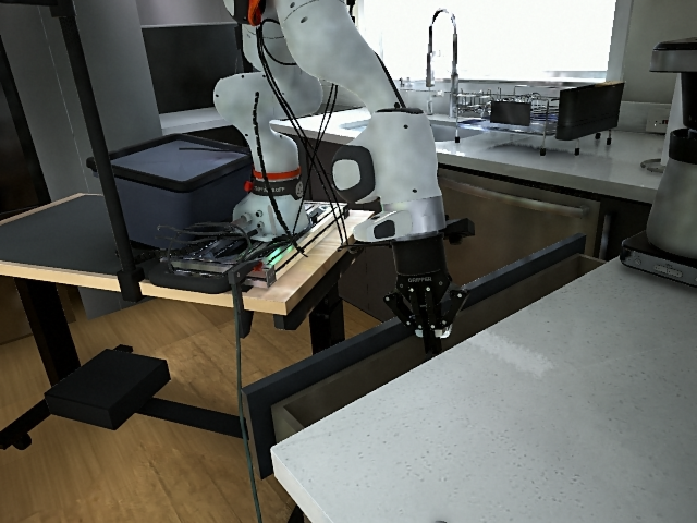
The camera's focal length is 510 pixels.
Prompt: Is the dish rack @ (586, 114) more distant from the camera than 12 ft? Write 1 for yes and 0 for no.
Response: 0

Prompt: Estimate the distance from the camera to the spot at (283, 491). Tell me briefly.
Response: Roughly 5.3 ft.

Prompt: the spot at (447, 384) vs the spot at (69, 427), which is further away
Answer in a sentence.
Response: The spot at (69, 427) is farther.

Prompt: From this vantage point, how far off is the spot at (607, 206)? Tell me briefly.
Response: Estimated at 4.4 ft.

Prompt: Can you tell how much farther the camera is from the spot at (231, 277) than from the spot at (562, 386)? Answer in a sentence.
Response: That's about 1.6 ft.

